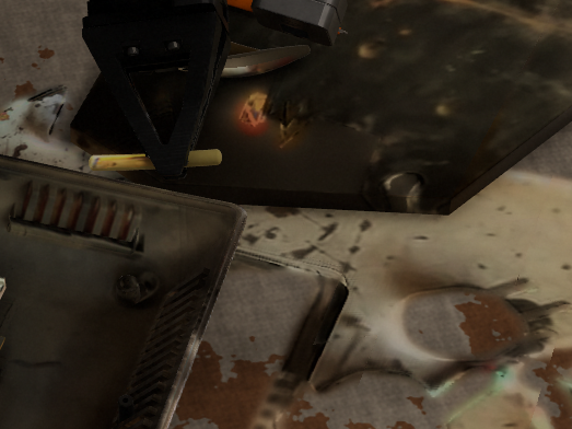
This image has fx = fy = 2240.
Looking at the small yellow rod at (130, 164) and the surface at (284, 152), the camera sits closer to the small yellow rod at (130, 164).
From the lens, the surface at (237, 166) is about 1.31 metres away.
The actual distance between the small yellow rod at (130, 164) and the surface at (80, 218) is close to 0.14 metres.
